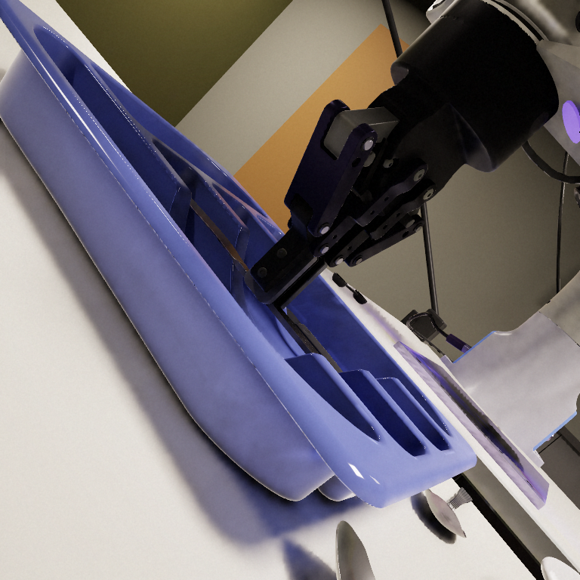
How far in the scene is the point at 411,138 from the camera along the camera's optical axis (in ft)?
0.863

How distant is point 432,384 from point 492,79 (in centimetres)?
54.2

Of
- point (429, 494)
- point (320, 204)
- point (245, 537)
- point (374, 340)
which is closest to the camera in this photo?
point (245, 537)

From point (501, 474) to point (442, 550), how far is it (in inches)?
13.22

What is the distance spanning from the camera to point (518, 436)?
72.1cm

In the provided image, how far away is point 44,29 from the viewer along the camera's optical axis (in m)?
0.338

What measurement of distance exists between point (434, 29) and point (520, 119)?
0.059 meters

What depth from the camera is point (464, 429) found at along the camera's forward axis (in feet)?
2.270

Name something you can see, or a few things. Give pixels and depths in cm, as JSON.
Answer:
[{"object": "spoon", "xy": [445, 511], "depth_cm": 35.6}, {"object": "knife", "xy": [237, 263], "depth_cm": 31.6}]

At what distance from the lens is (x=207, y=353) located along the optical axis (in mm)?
218

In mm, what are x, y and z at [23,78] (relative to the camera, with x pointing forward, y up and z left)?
(298, 110, 139)

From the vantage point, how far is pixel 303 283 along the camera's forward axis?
0.307 meters

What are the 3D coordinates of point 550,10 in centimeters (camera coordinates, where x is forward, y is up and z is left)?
(24.1, 11.8, -11.0)

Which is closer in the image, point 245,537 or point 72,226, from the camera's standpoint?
point 245,537

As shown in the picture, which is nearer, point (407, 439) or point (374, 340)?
point (407, 439)

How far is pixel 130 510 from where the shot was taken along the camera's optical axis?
0.508ft

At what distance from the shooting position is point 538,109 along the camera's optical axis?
0.265m

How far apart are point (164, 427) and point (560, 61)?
21.7cm
